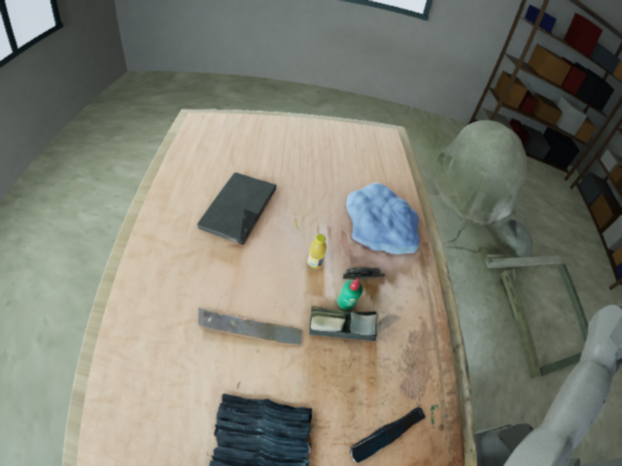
Distance to the sack near x=494, y=171 exceeds distance to the narrow black strip near x=378, y=442 by how much? -> 120.0 centimeters
How far apart, point to point, are the sack near x=494, y=171 and the dark rectangular slab near x=237, y=202? -> 171.5 centimeters
What's the spatial distance between the narrow black strip near x=378, y=442 and the long flat grey strip near x=269, y=334? -> 37.7 centimeters
